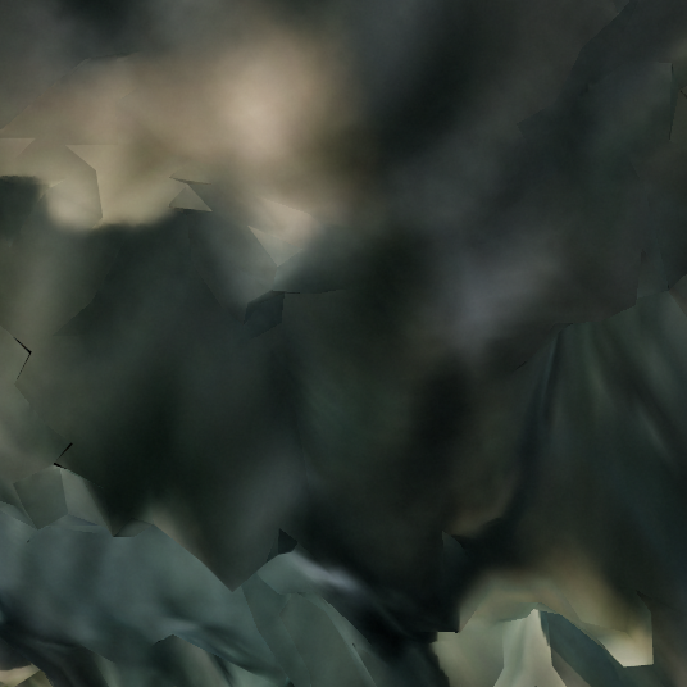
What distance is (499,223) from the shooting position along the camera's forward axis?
0.235ft

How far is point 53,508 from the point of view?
100 millimetres

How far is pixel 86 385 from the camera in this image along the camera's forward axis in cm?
8.5

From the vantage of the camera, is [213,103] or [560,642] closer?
[213,103]

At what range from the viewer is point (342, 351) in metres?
0.086

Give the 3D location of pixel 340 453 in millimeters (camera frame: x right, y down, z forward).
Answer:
(0, 15, 89)

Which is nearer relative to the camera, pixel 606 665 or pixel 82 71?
pixel 82 71

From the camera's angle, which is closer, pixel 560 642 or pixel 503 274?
pixel 503 274

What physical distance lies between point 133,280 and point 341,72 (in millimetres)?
38

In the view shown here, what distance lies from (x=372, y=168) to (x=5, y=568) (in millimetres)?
114

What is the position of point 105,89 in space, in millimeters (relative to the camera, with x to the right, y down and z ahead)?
(-24, -25, 67)

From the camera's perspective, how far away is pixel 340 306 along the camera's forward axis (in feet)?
0.281

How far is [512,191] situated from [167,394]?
51mm

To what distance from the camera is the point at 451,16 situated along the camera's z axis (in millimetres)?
63

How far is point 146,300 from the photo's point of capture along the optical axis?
87 mm

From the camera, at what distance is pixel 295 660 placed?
109 millimetres

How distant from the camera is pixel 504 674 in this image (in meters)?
0.096

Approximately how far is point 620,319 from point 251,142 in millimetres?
62

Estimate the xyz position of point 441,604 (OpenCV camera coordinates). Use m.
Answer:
(0.013, 0.034, 0.087)

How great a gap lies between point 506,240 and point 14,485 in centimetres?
7.1
